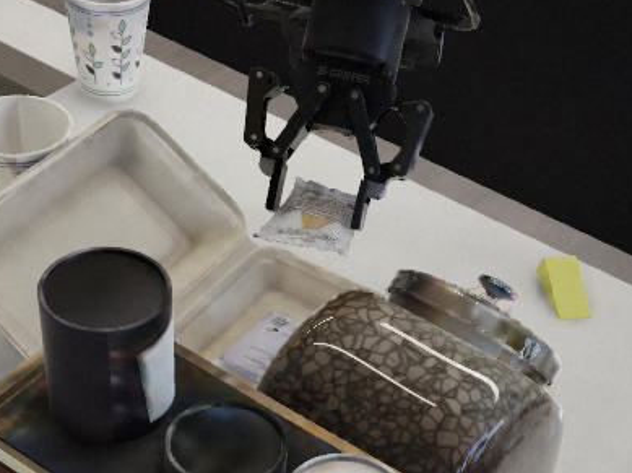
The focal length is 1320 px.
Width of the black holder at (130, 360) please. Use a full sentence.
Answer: To fit around the black holder at (130, 360), the fingers should spread 6.7 cm.
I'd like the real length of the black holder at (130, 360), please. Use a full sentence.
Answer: End to end, the black holder at (130, 360) spans about 10.5 cm.
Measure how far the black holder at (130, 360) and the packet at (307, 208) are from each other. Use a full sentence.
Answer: The distance from the black holder at (130, 360) to the packet at (307, 208) is 36.2 cm.
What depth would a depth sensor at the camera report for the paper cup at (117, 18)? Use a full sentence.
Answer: In camera coordinates, the paper cup at (117, 18) has a depth of 123.3 cm.
